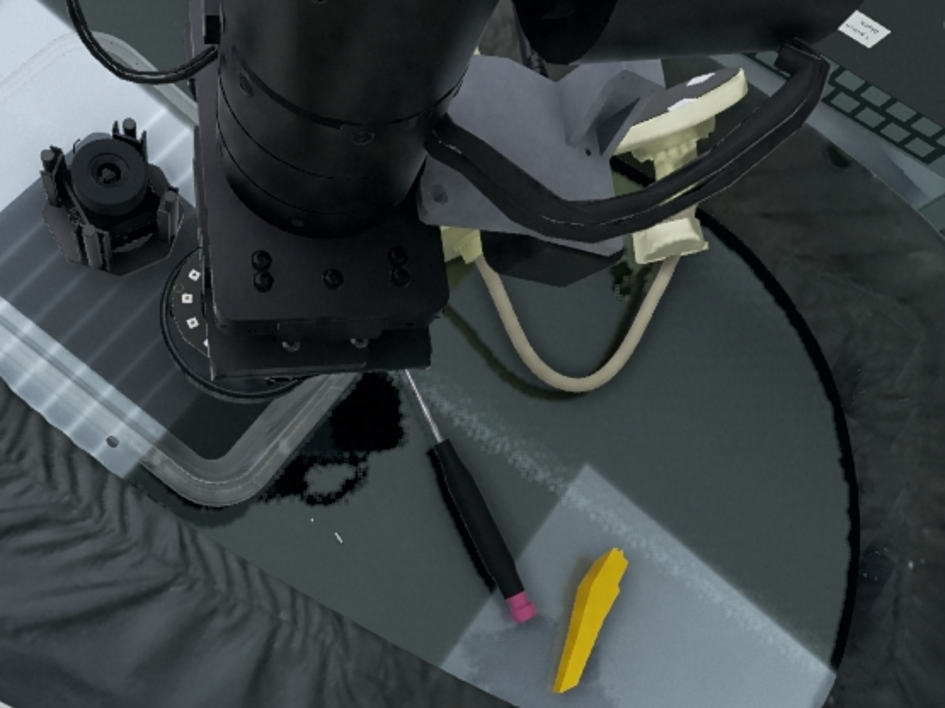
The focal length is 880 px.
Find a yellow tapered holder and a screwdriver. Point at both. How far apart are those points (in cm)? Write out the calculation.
Yellow tapered holder: pixel (588, 599), depth ≈ 38.6 cm
Screwdriver: pixel (465, 496), depth ≈ 38.6 cm
Gap in the image plane ≈ 7.1 cm
Depth gap = 38.6 - 38.6 = 0.0 cm
Total distance = √(gap in the image plane² + depth gap²) = √(7.1² + 0.0²) = 7.1 cm
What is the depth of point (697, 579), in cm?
41.3
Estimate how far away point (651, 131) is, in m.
0.396
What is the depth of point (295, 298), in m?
0.236
